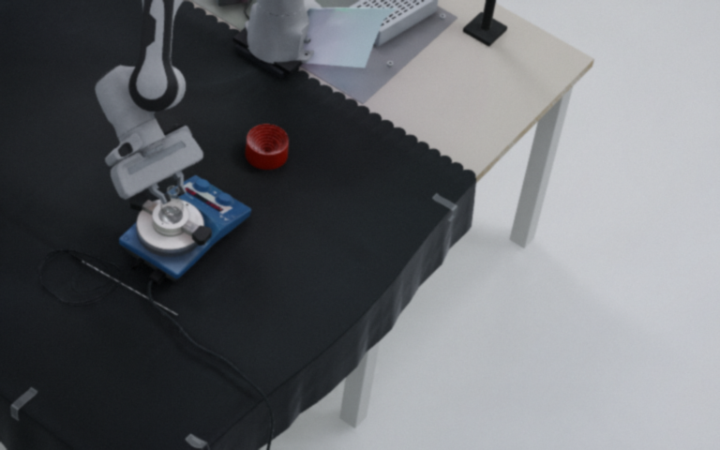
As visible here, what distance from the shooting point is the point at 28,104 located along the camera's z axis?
14.789ft

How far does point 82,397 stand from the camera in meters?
4.00

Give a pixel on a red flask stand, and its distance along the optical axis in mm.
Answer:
(271, 145), 4475 mm

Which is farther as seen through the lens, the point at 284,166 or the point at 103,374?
the point at 284,166

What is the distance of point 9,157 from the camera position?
4.40m

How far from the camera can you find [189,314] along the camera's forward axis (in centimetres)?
416.2

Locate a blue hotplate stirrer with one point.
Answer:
[218,215]

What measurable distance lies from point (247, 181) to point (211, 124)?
0.19 metres

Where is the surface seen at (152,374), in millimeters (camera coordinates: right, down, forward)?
(-427, 307, 4051)

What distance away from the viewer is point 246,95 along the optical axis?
15.074 feet

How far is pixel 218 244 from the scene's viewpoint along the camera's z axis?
429.4 cm

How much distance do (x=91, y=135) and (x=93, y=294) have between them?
46.0 cm

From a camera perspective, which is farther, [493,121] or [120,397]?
[493,121]

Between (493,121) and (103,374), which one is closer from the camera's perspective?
(103,374)

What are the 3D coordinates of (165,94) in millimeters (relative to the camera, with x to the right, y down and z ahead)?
(-395, -265, 3997)

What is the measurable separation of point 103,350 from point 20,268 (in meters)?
0.28

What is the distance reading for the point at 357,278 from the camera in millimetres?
4269

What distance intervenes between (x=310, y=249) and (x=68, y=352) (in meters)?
0.59

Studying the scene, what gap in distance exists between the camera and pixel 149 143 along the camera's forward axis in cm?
408.7

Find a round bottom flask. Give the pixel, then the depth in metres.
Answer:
(177, 204), 4.145 metres
